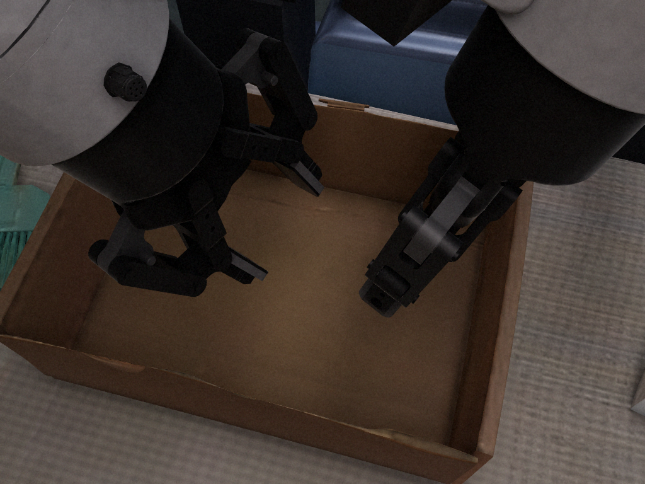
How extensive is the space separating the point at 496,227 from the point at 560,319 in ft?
0.336

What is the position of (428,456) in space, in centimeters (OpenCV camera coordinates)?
(6.9, 14.0, 43.2)

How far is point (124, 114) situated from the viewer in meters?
0.225

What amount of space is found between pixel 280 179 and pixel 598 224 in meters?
0.313

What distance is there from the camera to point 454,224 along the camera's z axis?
0.299 metres

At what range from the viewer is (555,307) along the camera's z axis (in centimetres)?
59.5

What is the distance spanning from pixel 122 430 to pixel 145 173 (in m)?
0.353

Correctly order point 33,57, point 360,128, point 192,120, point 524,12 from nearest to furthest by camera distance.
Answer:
point 33,57 < point 524,12 < point 192,120 < point 360,128

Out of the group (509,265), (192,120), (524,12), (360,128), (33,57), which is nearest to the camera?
(33,57)

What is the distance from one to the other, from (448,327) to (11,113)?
17.59 inches

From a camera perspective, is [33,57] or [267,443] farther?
[267,443]

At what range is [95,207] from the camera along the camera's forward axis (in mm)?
570

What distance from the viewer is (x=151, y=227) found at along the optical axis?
0.302m

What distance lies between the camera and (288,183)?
2.165 feet

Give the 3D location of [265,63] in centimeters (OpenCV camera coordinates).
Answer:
(-2.7, -8.5, 31.3)

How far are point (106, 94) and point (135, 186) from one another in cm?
5.5

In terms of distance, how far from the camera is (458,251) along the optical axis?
258 millimetres

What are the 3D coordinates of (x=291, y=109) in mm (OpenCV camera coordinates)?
(-16, -68, 338)

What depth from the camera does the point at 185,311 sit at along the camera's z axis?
59.3 centimetres

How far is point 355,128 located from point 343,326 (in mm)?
175

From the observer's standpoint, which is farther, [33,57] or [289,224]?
[289,224]

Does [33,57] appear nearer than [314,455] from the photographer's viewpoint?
Yes

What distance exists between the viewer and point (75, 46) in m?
0.200
